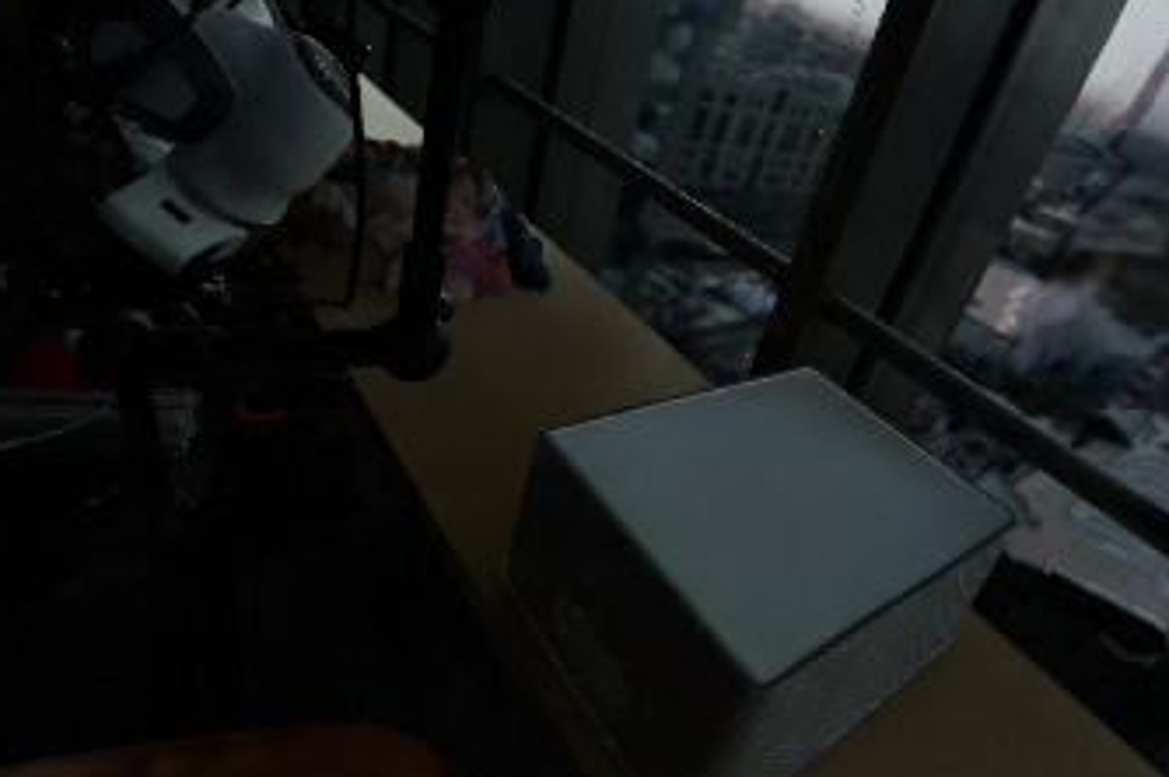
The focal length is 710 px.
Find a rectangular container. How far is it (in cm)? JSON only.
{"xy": [743, 645], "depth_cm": 44.6}
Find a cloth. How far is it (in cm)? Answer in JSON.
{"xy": [519, 260], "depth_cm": 111.9}
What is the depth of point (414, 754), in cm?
46.7
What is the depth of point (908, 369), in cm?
85.6
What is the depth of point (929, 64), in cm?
79.9
